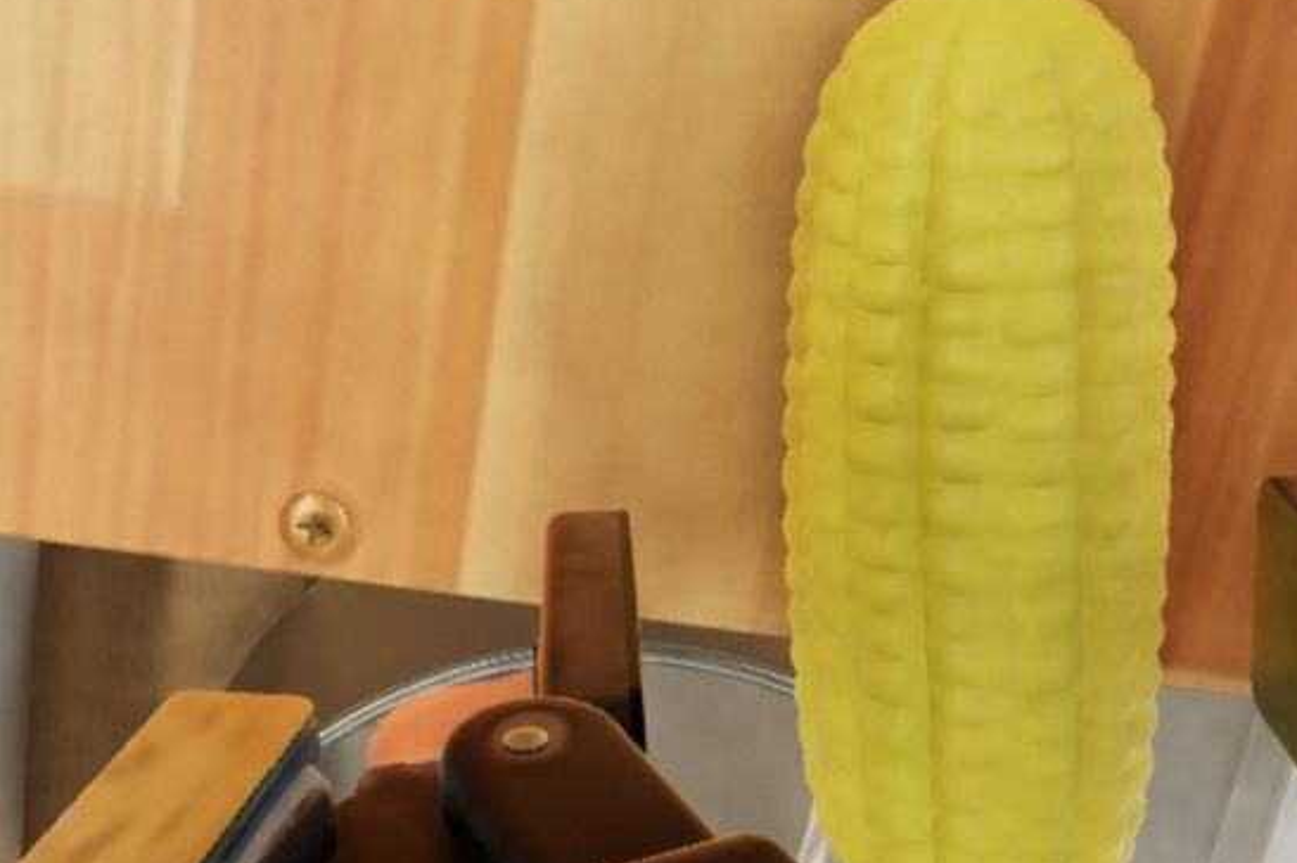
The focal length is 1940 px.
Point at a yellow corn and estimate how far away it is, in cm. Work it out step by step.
Pixel: (1030, 579)
Edges: (785, 459), (1171, 473)
Size in pixels = sqrt((1171 - 785)**2 + (473 - 459)**2) = 386 px
True size ~ 3.2 cm
Distance = focal length * true size / size in pixels = 1940 * 3.2 / 386 = 16.1 cm
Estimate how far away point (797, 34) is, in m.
0.175
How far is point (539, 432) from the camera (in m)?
0.188
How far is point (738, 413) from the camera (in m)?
0.187
